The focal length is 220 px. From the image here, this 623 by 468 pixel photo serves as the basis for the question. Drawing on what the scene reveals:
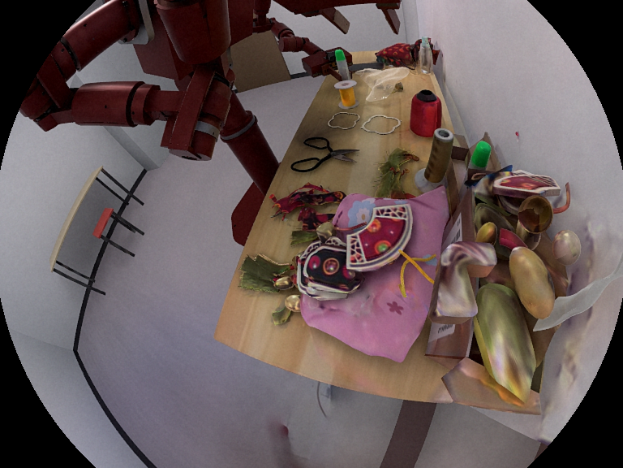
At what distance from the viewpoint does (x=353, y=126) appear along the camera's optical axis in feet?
1.562

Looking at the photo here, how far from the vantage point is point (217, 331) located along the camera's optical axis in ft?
1.083

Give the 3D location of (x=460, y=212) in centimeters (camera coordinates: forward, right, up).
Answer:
(21.2, 17.2, 2.5)

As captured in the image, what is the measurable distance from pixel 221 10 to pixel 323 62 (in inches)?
20.24

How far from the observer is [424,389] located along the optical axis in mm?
211

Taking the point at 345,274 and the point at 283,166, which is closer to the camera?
the point at 345,274

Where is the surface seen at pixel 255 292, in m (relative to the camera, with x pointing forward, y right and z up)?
(0.347, -0.094, -0.098)

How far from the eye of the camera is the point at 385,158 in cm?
40.7

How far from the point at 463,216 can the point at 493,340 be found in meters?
0.141

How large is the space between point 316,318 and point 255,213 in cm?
90.2

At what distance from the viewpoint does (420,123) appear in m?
0.382

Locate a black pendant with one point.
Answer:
(338, 278)

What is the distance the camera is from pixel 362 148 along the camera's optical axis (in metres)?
0.436

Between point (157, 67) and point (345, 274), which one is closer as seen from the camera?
point (345, 274)

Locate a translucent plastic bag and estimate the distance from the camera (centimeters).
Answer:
[375,79], 51.1 centimeters

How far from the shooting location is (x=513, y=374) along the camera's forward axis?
0.086 meters

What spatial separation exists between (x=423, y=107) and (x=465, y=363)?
431 mm

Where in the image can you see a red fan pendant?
(367, 241)

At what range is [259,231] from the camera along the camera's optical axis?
1.328 feet

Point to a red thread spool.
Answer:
[421, 117]

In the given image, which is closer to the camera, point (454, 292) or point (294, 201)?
point (454, 292)
